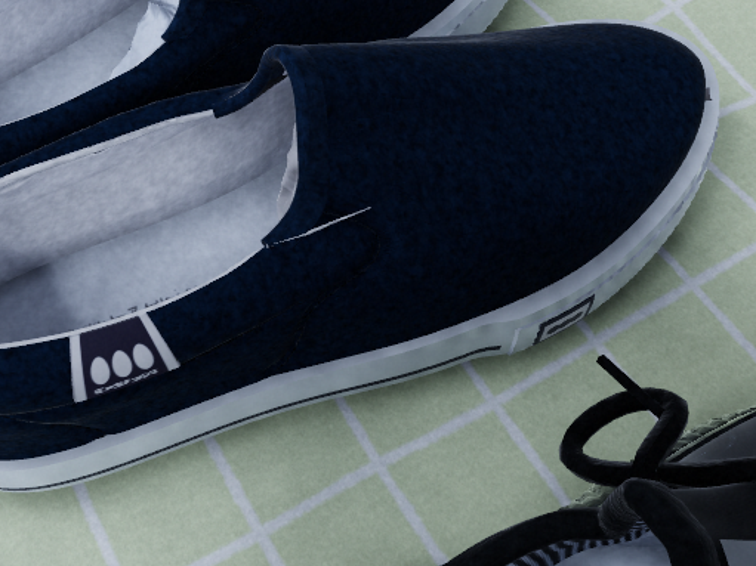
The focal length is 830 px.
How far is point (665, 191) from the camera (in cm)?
25.0
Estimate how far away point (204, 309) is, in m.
0.201
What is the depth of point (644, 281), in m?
0.267
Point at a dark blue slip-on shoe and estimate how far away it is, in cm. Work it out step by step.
Position in the image: (441, 225)
Edges: (248, 81), (342, 395)
Apparent size = sqrt((342 - 248)^2 + (395 - 81)^2) = 328 px
True size: about 9.3 cm
Distance = focal length * true size / apparent size = 830 * 9.3 / 328 = 23.5 cm
